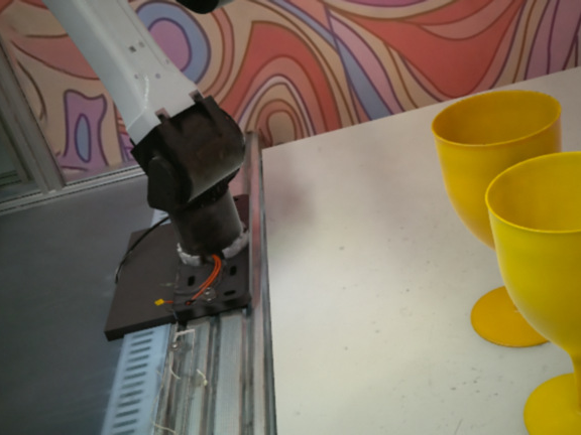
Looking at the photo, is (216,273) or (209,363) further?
(216,273)

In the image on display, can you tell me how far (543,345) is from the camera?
0.521 m

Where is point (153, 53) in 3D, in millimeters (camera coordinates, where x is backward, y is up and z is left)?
(-653, 142, 118)

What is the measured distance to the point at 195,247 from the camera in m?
0.708

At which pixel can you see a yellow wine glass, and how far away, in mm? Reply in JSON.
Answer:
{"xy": [552, 226], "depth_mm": 434}

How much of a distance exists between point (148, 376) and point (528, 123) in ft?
1.172

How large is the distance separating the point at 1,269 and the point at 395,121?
497mm

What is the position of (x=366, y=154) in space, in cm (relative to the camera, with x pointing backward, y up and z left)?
(-86.4, 7.3, -8.9)

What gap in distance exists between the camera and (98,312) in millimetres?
726

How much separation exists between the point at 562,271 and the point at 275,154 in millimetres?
599

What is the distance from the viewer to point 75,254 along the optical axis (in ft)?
2.775

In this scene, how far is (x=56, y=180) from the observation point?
3.320ft

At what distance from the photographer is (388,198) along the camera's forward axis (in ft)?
2.496

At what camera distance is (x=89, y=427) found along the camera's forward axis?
0.583 metres

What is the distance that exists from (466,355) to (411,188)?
26.8 centimetres

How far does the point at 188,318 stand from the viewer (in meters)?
0.659

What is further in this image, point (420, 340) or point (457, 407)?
point (420, 340)
